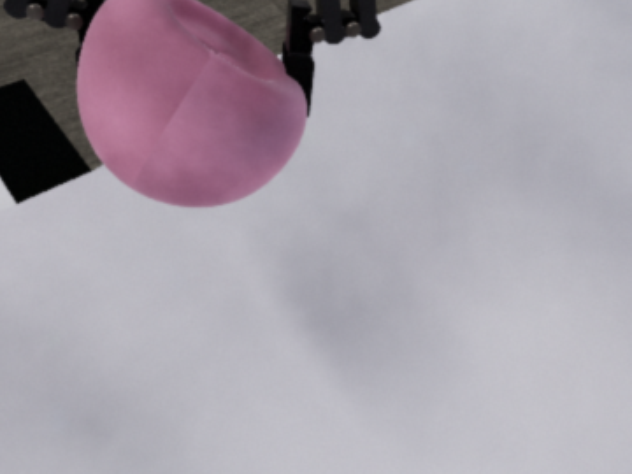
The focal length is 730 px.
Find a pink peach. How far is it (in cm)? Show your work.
Position in the image: (153, 65)
Edges: (84, 40), (280, 171)
Size in pixels = √((280 - 84)² + (171 - 40)²) = 236 px
True size ≈ 6.0 cm
Distance = focal length × true size / size in pixels = 730 × 6.0 / 236 = 18.6 cm
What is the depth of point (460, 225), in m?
0.38
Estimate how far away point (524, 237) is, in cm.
37.7
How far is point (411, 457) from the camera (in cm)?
29.1
